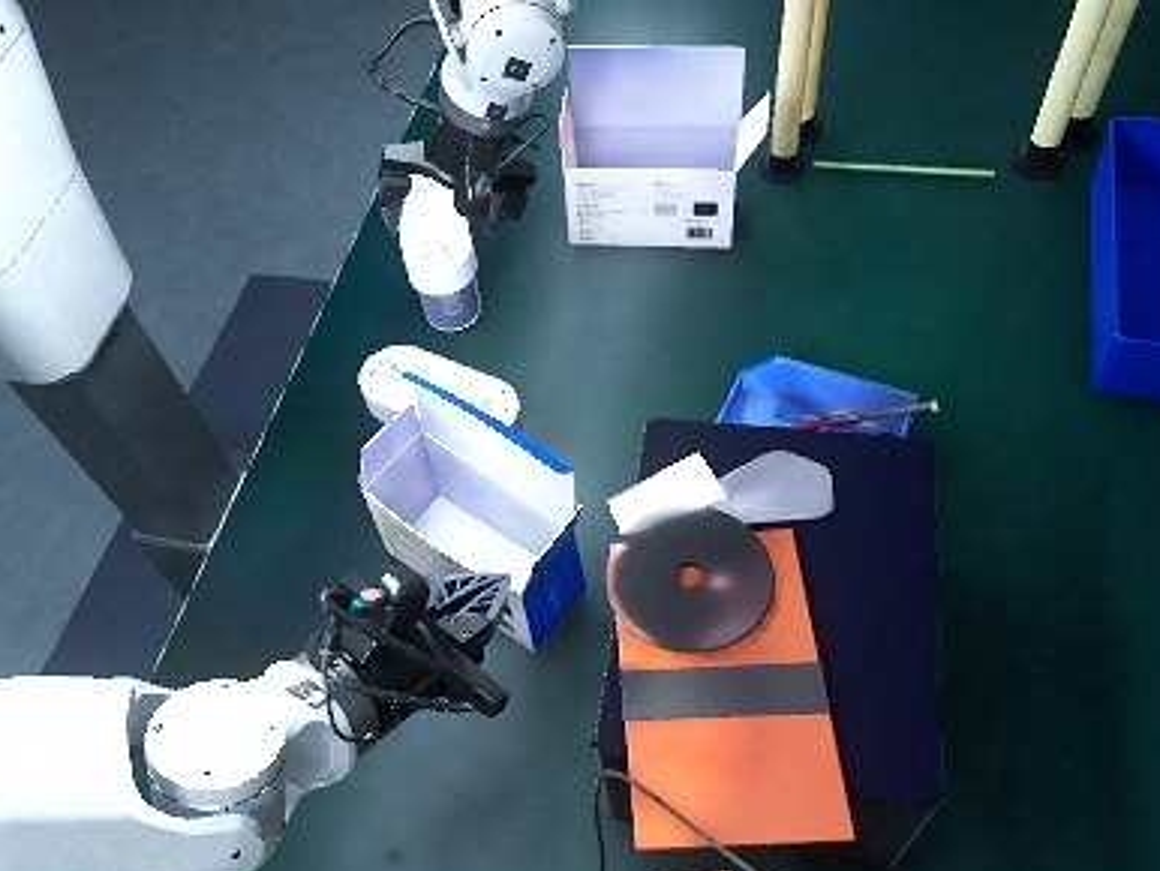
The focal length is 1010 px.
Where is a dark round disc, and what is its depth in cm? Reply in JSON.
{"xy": [662, 620], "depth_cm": 66.6}
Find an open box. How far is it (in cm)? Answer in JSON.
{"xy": [641, 109], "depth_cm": 103.2}
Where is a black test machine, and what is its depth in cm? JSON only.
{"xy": [882, 635], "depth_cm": 64.7}
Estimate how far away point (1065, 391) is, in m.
0.899
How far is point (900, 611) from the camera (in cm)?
65.4
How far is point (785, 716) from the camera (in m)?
0.624
